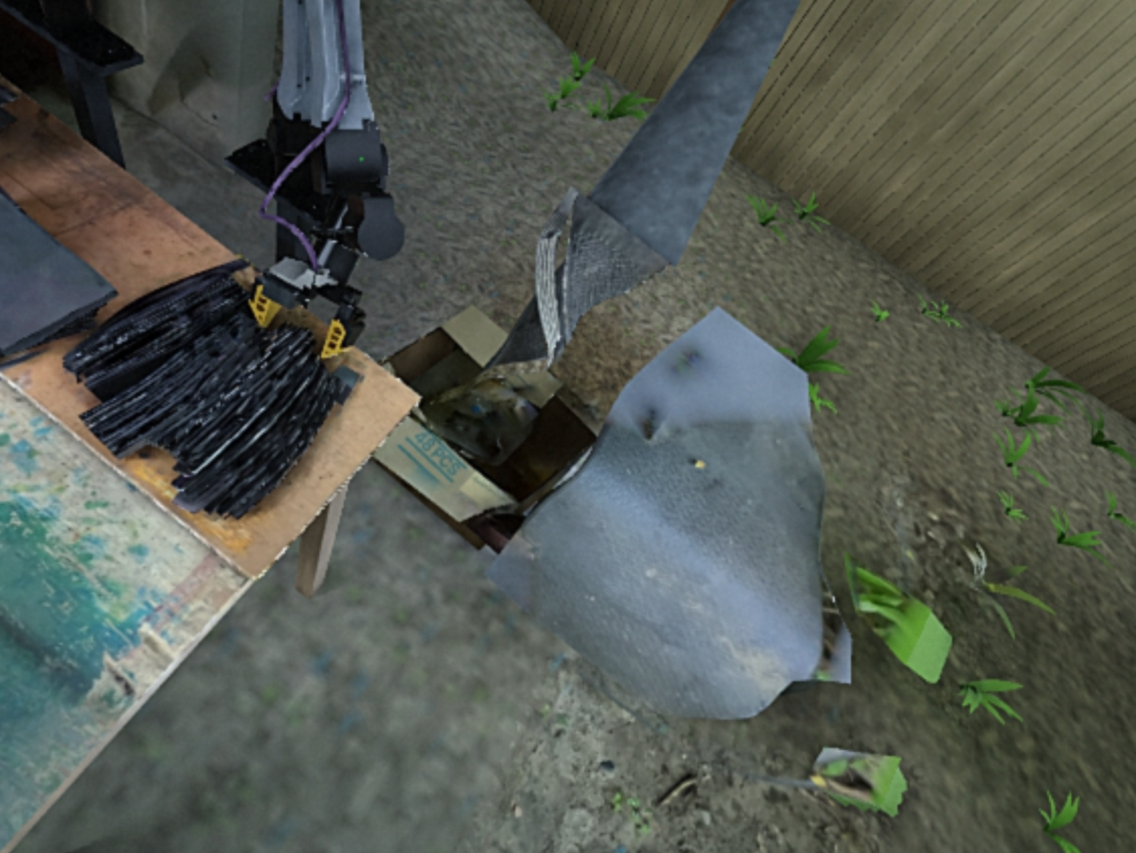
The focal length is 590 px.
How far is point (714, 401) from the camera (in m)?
1.449
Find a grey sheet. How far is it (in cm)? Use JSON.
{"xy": [639, 564], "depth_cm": 124.0}
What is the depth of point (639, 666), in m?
1.323
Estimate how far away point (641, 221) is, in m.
0.905
